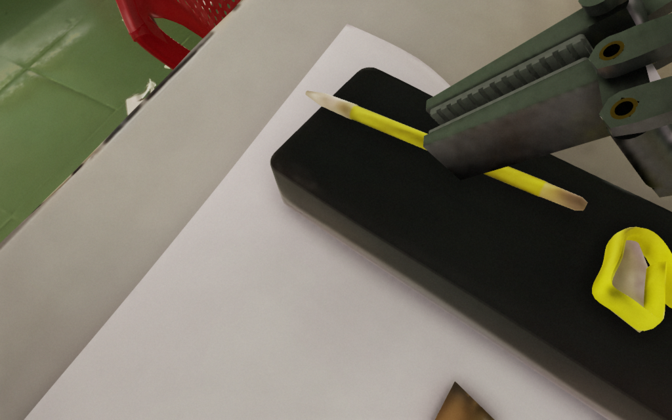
<question>Looking at this photo, what's the depth of the spot at (155, 56)? [cm]</question>
<answer>Around 75.9 cm.</answer>
<question>Which one is more in the foreground, the spot at (610, 291) or the yellow pencil at pixel (381, 120)?</question>
<answer>The spot at (610, 291).</answer>
<question>What is the true 3D distance from the spot at (304, 170) to the yellow pencil at pixel (381, 120)? [cm]</question>
<answer>Around 4.1 cm.</answer>
<question>How much more remote from the camera is the spot at (224, 188) than the spot at (365, 119)? [cm]</question>
<answer>Around 5.7 cm.</answer>
<question>Tell me the distance between the camera and the spot at (68, 275). [cm]</question>
<answer>Around 24.5 cm.</answer>
<question>In this picture, how far from the camera is the spot at (304, 170)? [cm]</question>
<answer>Around 21.9 cm.</answer>
<question>How much distance separates the camera from the spot at (164, 190)? [cm]</question>
<answer>Around 26.5 cm.</answer>
